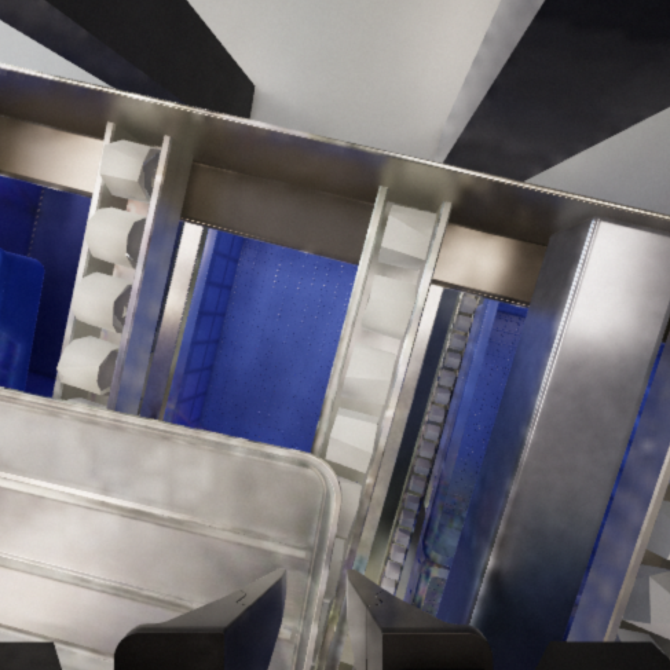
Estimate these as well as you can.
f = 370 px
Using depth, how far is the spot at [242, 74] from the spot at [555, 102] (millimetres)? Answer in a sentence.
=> distance from the spot at [242, 74] to the spot at [555, 102] is roughly 731 mm
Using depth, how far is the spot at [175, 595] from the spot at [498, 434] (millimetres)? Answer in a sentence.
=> distance from the spot at [175, 595] to the spot at [498, 434] is roughly 195 mm
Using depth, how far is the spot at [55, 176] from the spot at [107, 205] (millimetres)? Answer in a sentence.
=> distance from the spot at [55, 176] to the spot at [107, 205] is roughly 73 mm
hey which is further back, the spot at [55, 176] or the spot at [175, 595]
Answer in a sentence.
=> Of the spot at [55, 176] and the spot at [175, 595], the camera is farther from the spot at [55, 176].
